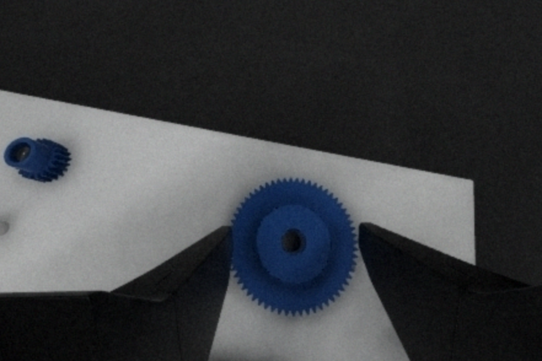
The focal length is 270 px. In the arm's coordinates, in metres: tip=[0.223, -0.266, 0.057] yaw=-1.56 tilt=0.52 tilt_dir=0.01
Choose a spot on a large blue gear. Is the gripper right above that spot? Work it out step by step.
Large blue gear: pixel (333, 237)
Where the gripper would land: (290, 238)
Error right in the picture ≈ 0.020 m
Error up in the picture ≈ 0.000 m
Picture right, in the arm's axes = (cos(yaw), sin(yaw)) = (cos(-1.56), sin(-1.56)) = (0.011, -1.000)
Picture up, in the arm's axes = (-sin(yaw), cos(yaw)) = (1.000, 0.011)
Move = error right × picture right + error up × picture up = 0.020 × (0.011, -1.000) + 0.000 × (1.000, 0.011) = (0.000, -0.020) m
Target = tip + move = (0.223, -0.266) + (0.000, -0.020) = (0.223, -0.286) m
Length of the move = √(0.000² + (-0.020)²) = 0.02000 m
Lined up (within 0.02 m)? 0.02000 ≥ 0.02, so no
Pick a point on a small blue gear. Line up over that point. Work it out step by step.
Small blue gear: pixel (37, 167)
Where the gripper would land: (290, 238)
Error right in the picture ≈ -0.129 m
Error up in the picture ≈ 0.037 m
Picture right, in the arm's axes = (cos(yaw), sin(yaw)) = (cos(-1.56), sin(-1.56)) = (0.011, -1.000)
Picture up, in the arm's axes = (-sin(yaw), cos(yaw)) = (1.000, 0.011)
Move = error right × picture right + error up × picture up = -0.129 × (0.011, -1.000) + 0.037 × (1.000, 0.011) = (0.036, 0.129) m
Target = tip + move = (0.223, -0.266) + (0.036, 0.129) = (0.259, -0.137) m
Length of the move = √(0.036² + 0.129²) = 0.134 m
Lined up to begin with (within 0.02 m)? 0.134 ≥ 0.02, so no
